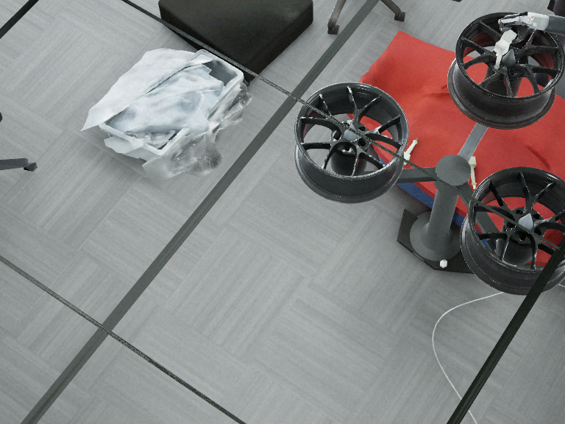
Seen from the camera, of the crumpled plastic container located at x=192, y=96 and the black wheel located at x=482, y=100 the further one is the crumpled plastic container.
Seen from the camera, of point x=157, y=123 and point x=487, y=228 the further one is point x=157, y=123.
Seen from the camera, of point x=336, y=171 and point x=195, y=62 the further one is point x=195, y=62.
